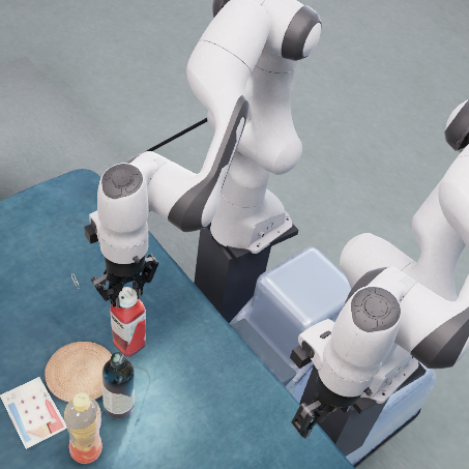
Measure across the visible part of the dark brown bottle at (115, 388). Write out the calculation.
Physical size ≈ 6.5 cm
Opposite edges: (102, 388), (134, 388)
Apparent size = 134 - 102 = 32 px
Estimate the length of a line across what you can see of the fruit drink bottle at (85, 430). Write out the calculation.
Physical size ≈ 5.8 cm
Opposite edges: (68, 432), (99, 429)
Apparent size = √((99 - 68)² + (432 - 429)²) = 31 px
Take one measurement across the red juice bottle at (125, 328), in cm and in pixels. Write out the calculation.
Physical size ≈ 7.6 cm
Opposite edges: (111, 330), (145, 326)
Apparent size = √((145 - 111)² + (330 - 326)²) = 34 px
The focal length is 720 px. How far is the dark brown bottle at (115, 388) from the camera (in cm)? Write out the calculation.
Distance from the camera = focal length × physical size / apparent size = 720 × 6.5 / 32 = 146.2 cm
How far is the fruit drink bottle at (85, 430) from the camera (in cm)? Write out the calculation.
Distance from the camera = focal length × physical size / apparent size = 720 × 5.8 / 31 = 134.7 cm
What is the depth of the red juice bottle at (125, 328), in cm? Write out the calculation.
Distance from the camera = focal length × physical size / apparent size = 720 × 7.6 / 34 = 160.9 cm
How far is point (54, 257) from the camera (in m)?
1.806
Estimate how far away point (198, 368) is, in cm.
164.4
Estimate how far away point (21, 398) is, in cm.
154.7
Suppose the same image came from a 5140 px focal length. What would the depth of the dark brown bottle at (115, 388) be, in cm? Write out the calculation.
Distance from the camera = focal length × physical size / apparent size = 5140 × 6.5 / 32 = 1044.1 cm
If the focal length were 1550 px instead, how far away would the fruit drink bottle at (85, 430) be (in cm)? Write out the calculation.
Distance from the camera = focal length × physical size / apparent size = 1550 × 5.8 / 31 = 290.0 cm
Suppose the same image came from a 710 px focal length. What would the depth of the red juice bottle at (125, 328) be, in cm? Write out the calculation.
Distance from the camera = focal length × physical size / apparent size = 710 × 7.6 / 34 = 158.7 cm
